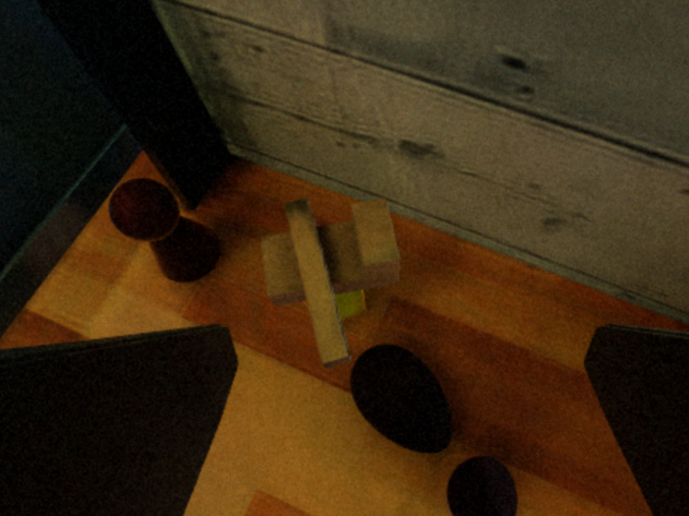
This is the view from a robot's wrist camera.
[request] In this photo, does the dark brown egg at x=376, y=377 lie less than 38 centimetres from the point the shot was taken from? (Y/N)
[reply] Y
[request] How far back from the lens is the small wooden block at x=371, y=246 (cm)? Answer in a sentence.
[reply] The camera is 18.7 centimetres from the small wooden block at x=371, y=246.
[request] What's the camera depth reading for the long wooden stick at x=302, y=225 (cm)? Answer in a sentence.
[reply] I'd estimate 19.7 centimetres.
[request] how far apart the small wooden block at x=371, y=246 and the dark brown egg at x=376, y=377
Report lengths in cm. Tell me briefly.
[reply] ~6.7 centimetres
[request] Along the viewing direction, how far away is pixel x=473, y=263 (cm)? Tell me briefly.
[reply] Looks like 27.4 centimetres.
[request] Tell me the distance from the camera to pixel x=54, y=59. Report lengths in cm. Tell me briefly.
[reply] Close to 32.4 centimetres.
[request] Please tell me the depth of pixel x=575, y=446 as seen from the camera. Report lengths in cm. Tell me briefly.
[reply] Around 23.1 centimetres.
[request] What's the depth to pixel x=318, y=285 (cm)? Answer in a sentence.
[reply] The depth is 18.6 centimetres.
